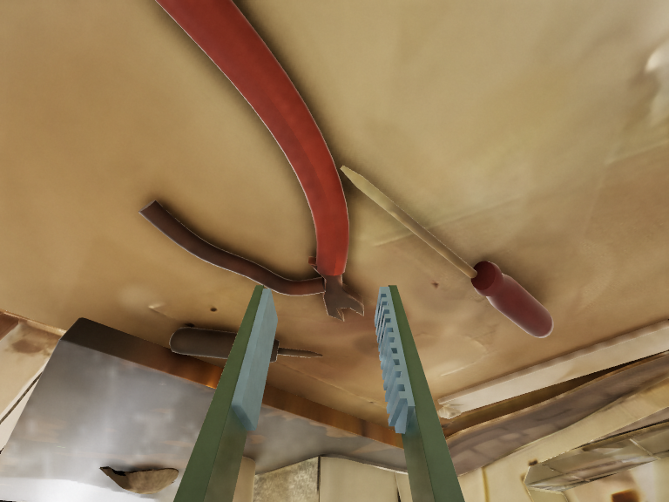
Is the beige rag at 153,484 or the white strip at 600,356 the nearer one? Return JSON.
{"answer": "white strip"}
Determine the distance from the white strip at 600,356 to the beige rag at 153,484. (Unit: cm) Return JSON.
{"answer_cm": 59.8}
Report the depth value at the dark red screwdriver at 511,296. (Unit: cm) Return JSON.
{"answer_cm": 16.8}
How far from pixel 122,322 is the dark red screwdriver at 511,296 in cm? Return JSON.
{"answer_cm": 30.1}
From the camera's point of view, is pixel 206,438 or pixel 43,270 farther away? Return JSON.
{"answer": "pixel 43,270"}
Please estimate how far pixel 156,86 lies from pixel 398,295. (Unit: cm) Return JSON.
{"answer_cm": 13.5}
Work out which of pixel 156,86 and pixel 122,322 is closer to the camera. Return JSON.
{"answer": "pixel 156,86"}
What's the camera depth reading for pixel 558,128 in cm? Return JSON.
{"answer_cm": 12.3}
